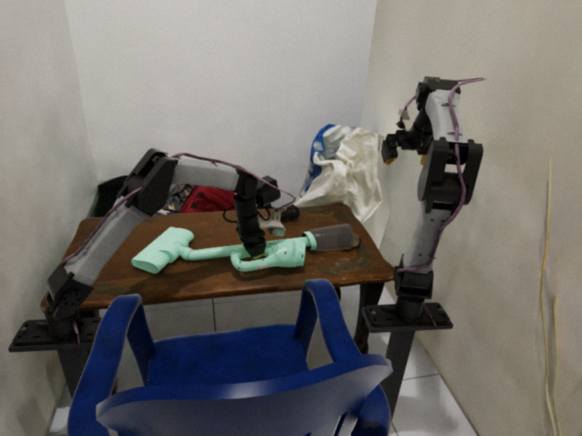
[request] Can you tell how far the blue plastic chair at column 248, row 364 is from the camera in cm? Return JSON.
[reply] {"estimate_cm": 88.9}
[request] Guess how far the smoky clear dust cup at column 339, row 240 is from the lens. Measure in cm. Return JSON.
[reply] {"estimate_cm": 125.6}
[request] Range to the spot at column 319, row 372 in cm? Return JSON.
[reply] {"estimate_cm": 33.1}
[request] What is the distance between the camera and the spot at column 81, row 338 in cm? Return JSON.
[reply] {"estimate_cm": 87.5}
